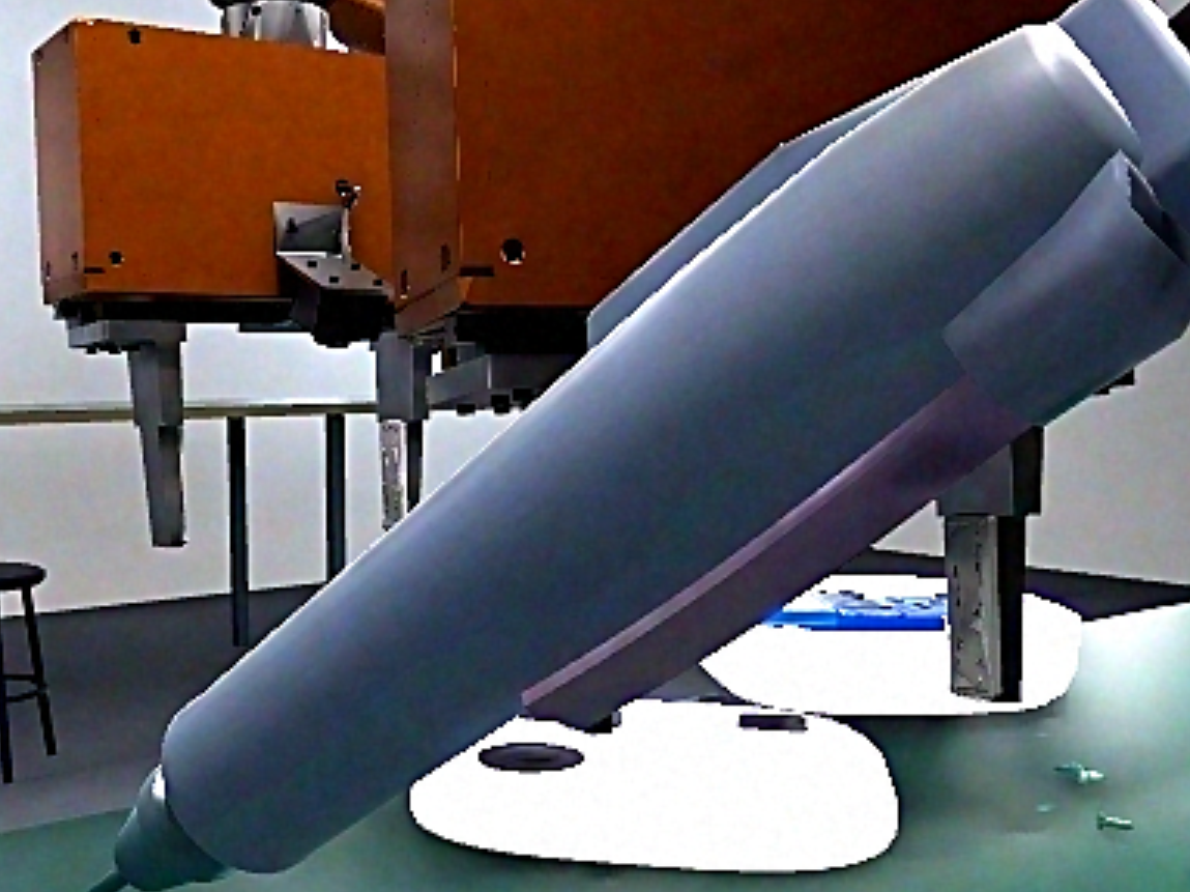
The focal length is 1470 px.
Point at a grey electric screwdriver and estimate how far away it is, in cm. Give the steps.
Position in the image: (747, 442)
Edge pixels: (572, 370), (749, 630)
Span in pixels = √((749 - 572)² + (630 - 370)²) = 315 px
True span ≈ 4.0 cm
Depth = focal length × true span / span in pixels = 1470 × 4.0 / 315 = 18.7 cm
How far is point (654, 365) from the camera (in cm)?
17.7
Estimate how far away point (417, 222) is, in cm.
28.6
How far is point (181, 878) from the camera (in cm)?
25.2
